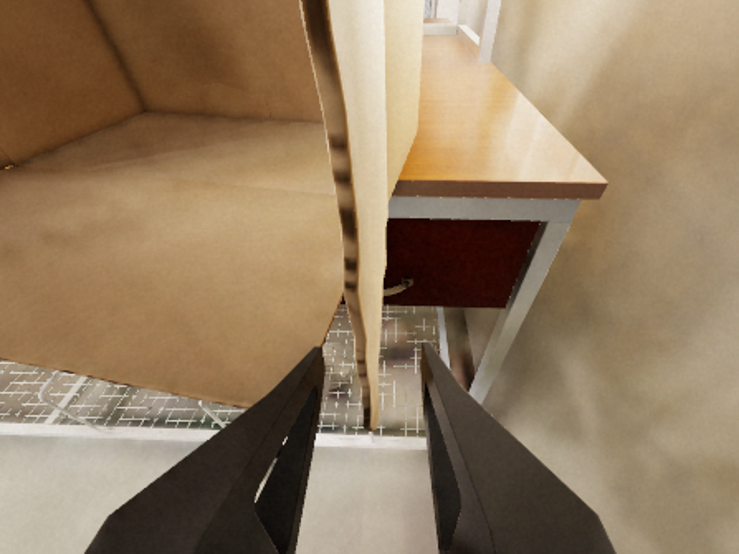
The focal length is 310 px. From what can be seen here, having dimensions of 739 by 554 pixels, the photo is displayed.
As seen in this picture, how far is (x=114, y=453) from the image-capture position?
0.981 meters

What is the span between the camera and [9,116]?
12.53 inches

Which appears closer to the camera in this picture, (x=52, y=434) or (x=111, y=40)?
(x=111, y=40)

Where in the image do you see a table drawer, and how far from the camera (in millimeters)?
(425, 262), 361 millimeters

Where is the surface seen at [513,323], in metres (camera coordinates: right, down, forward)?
(0.209, 0.067, 0.426)

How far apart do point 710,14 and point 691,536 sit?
0.501 meters

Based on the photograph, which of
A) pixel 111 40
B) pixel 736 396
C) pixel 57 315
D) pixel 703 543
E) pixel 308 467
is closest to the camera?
pixel 308 467

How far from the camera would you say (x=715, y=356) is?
25.6 centimetres

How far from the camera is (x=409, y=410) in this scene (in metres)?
1.007

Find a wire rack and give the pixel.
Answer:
[152, 434]

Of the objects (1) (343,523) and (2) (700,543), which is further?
(1) (343,523)

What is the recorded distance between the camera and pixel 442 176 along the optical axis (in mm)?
290

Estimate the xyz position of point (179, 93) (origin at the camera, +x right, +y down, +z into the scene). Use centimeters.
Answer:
(-24.0, -23.4, 41.3)

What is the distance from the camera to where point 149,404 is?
1087 millimetres

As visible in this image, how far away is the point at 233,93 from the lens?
394 millimetres

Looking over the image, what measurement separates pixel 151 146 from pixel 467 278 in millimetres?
387

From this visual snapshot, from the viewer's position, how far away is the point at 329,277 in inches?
7.43

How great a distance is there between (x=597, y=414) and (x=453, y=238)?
0.343 meters

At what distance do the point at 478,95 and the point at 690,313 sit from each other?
1.340ft
